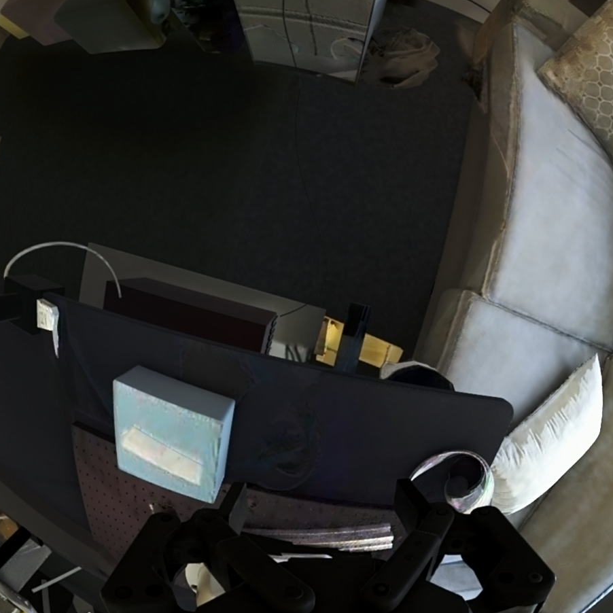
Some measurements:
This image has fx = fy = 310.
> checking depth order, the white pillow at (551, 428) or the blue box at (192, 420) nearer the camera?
The blue box.
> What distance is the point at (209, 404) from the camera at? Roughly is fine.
0.27m.
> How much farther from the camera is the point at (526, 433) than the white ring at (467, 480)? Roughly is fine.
0.29m.
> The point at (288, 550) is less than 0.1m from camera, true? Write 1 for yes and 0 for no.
0
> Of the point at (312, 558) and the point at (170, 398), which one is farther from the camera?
The point at (170, 398).
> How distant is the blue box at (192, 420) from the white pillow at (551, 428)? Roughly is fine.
0.76m.
